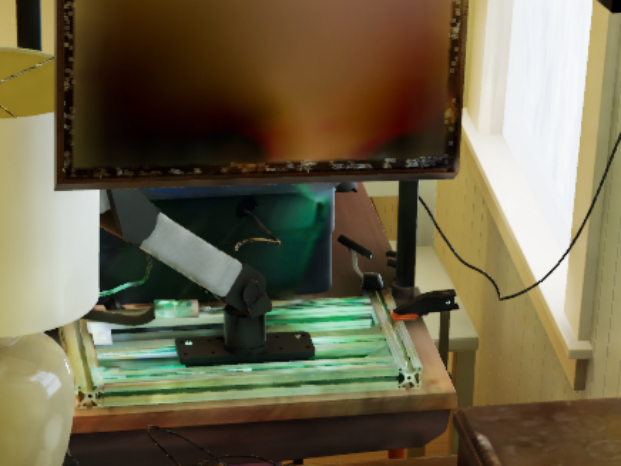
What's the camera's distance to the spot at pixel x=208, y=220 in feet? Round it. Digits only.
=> 16
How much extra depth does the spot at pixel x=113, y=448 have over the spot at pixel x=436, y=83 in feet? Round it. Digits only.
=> 3
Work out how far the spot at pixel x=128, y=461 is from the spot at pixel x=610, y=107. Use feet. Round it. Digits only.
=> 3
